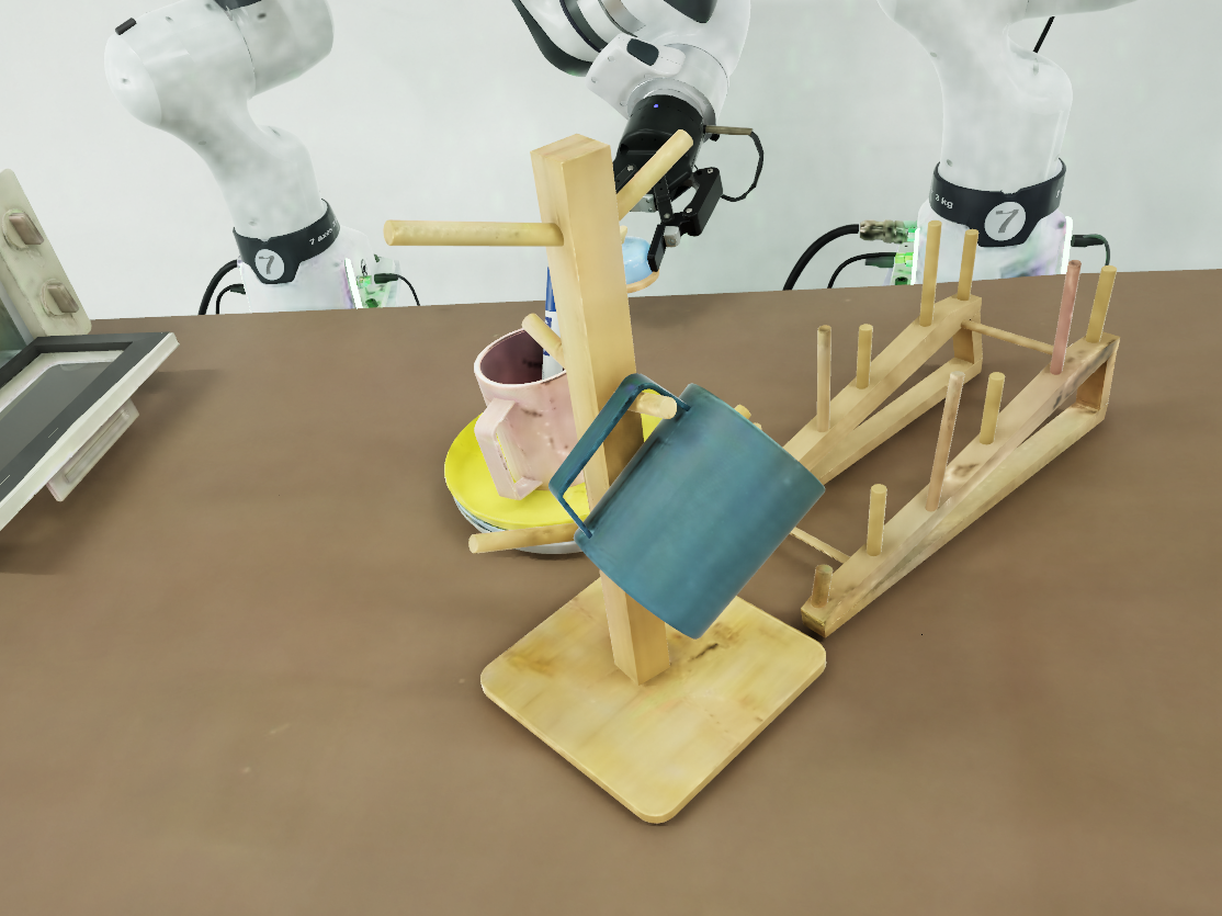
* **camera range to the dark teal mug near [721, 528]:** 46 centimeters.
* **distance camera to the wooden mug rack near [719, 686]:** 61 centimeters.
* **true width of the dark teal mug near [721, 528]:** 10 centimeters.
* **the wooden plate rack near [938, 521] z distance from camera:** 65 centimeters.
